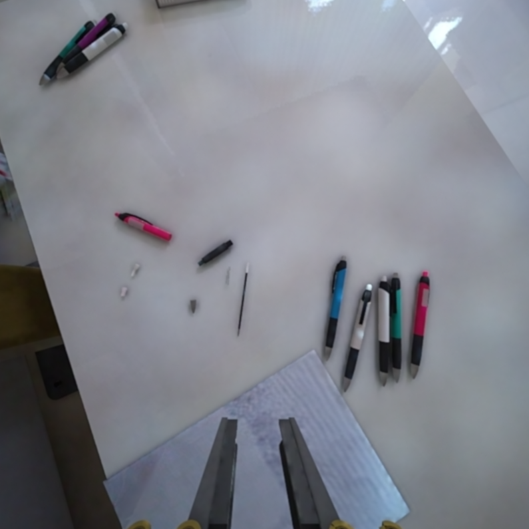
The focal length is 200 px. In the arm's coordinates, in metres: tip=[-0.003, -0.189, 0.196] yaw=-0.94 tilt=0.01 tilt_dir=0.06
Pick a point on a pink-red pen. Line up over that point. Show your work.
Pink-red pen: pixel (414, 359)
Going straight down, the gripper lands at: (254, 371)
Error right in the picture: about 0.201 m
Error up in the picture: about 0.018 m
Picture right, in the arm's axes = (cos(yaw), sin(yaw)) = (cos(-0.94), sin(-0.94)) = (0.590, -0.808)
Picture up, in the arm's axes = (-sin(yaw), cos(yaw)) = (0.808, 0.590)
Move = error right * picture right + error up * picture up = 0.201 * (0.590, -0.808) + 0.018 * (0.808, 0.590) = (0.133, -0.152) m
Goal = tip + move = (-0.003, -0.189) + (0.133, -0.152) = (0.130, -0.341) m
Distance to move = sqrt(0.133^2 + (-0.152)^2) = 0.202 m
Lined up already (within 0.02 m)? 0.202 >= 0.02, so no
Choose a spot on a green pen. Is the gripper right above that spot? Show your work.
Green pen: pixel (396, 362)
Going straight down, the gripper lands at: (254, 371)
Error right in the picture: about 0.177 m
Error up in the picture: about 0.014 m
Picture right, in the arm's axes = (cos(yaw), sin(yaw)) = (cos(-0.94), sin(-0.94)) = (0.590, -0.808)
Picture up, in the arm's axes = (-sin(yaw), cos(yaw)) = (0.808, 0.590)
Move = error right * picture right + error up * picture up = 0.177 * (0.590, -0.808) + 0.014 * (0.808, 0.590) = (0.116, -0.135) m
Goal = tip + move = (-0.003, -0.189) + (0.116, -0.135) = (0.113, -0.324) m
Distance to move = sqrt(0.116^2 + (-0.135)^2) = 0.178 m
Lined up (within 0.02 m)? 0.178 >= 0.02, so no
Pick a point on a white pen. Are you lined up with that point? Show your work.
White pen: pixel (350, 359)
Going straight down, the gripper lands at: (254, 371)
Error right in the picture: about 0.120 m
Error up in the picture: about 0.018 m
Picture right, in the arm's axes = (cos(yaw), sin(yaw)) = (cos(-0.94), sin(-0.94)) = (0.590, -0.808)
Picture up, in the arm's axes = (-sin(yaw), cos(yaw)) = (0.808, 0.590)
Move = error right * picture right + error up * picture up = 0.120 * (0.590, -0.808) + 0.018 * (0.808, 0.590) = (0.085, -0.086) m
Goal = tip + move = (-0.003, -0.189) + (0.085, -0.086) = (0.082, -0.275) m
Distance to move = sqrt(0.085^2 + (-0.086)^2) = 0.121 m
Lined up (within 0.02 m)? 0.121 >= 0.02, so no
